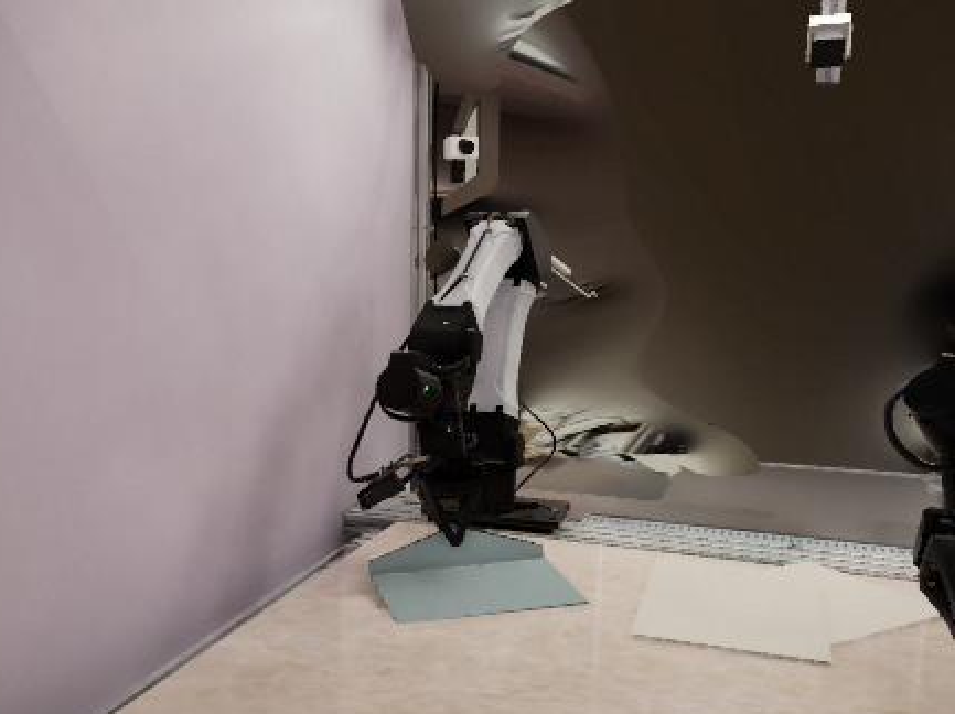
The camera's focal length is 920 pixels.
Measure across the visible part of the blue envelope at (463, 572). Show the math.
True size ≈ 21.9 cm
Edge pixels: (373, 582), (551, 564)
Size in pixels = √((551 - 373)² + (582 - 564)²) = 179 px
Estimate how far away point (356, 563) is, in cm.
114.1
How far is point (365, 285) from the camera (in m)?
1.39
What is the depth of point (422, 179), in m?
1.54
